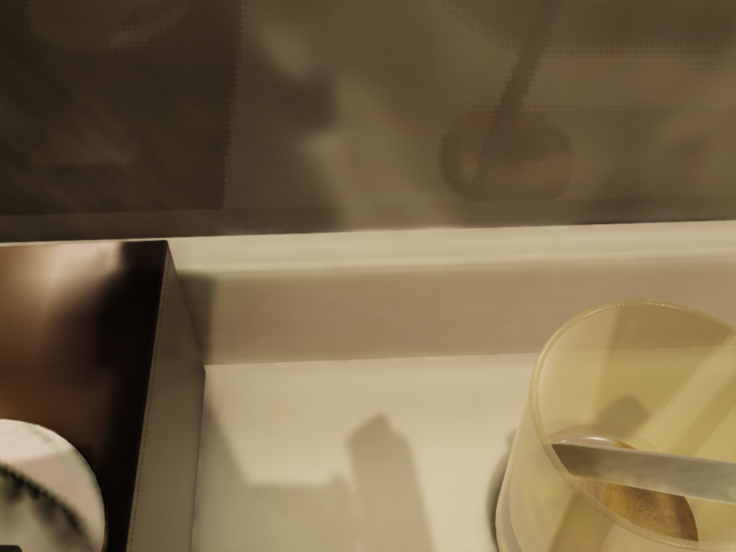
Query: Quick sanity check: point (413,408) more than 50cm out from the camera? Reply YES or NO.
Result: NO
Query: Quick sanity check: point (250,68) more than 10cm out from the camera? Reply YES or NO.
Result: YES
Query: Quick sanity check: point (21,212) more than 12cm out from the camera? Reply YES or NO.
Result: YES
